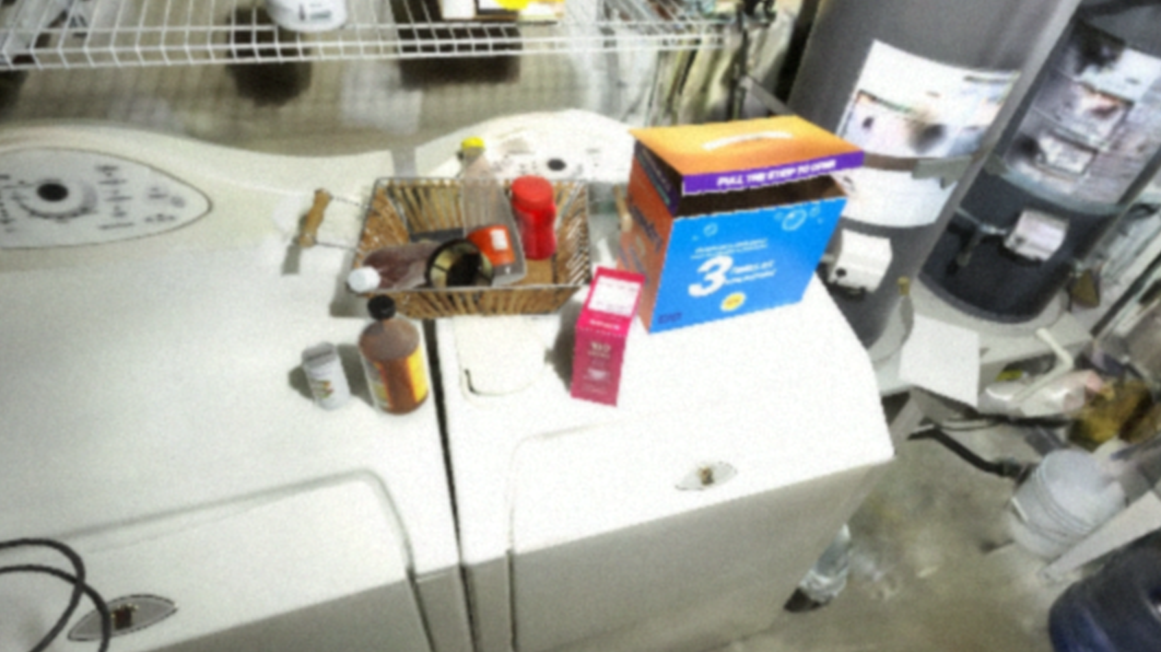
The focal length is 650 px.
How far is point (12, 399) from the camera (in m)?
0.789
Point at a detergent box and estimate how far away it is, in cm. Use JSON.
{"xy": [742, 182], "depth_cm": 84.7}
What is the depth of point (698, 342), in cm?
103.0
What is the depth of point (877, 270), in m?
1.423
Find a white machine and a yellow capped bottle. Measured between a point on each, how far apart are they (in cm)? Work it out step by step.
White machine: pixel (761, 502), depth ~ 99.2 cm
Yellow capped bottle: pixel (501, 241), depth ~ 98.5 cm
Offset across the image ~ 55.9 cm
Depth offset = 99.2 - 98.5 = 0.7 cm
Total distance = sqrt(offset across the image**2 + depth offset**2) = sqrt(55.9**2 + 0.7**2) = 55.9 cm
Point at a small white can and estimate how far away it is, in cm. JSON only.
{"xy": [329, 375], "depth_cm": 80.4}
